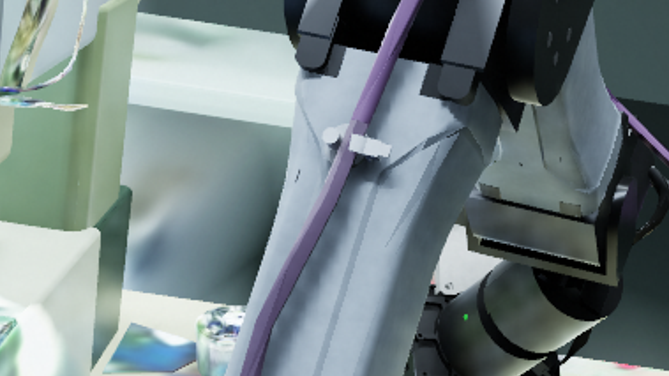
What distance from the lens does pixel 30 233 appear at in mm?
1025

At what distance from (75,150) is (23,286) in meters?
0.133

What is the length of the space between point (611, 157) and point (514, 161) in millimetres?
52

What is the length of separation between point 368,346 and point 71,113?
0.559 m

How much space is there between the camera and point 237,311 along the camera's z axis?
3.800 feet

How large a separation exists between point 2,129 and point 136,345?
374 mm

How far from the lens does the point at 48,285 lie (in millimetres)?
934

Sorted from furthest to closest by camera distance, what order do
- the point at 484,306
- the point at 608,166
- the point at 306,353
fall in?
the point at 484,306 > the point at 608,166 > the point at 306,353

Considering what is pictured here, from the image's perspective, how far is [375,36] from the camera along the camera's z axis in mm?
538

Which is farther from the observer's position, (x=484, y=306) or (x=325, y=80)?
(x=484, y=306)

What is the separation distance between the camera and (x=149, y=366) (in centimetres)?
113.8

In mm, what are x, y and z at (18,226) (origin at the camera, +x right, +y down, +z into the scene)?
(-203, 25, 1036)

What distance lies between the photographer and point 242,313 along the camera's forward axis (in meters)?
1.155

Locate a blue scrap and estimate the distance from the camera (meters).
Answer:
(166, 357), 1.159 meters

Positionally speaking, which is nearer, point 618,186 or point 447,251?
point 618,186

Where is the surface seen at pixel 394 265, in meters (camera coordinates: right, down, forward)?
(0.019, 0.025, 0.507)

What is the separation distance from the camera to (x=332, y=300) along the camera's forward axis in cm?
50.4

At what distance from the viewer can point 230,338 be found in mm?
1126
